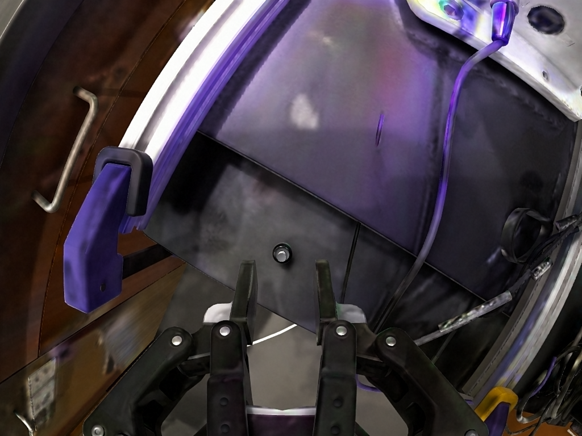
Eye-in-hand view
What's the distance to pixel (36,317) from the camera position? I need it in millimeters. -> 222
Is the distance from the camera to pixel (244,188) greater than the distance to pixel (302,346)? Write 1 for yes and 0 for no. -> 0
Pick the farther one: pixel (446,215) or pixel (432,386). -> pixel (446,215)
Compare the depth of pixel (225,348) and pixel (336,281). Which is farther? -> pixel (336,281)
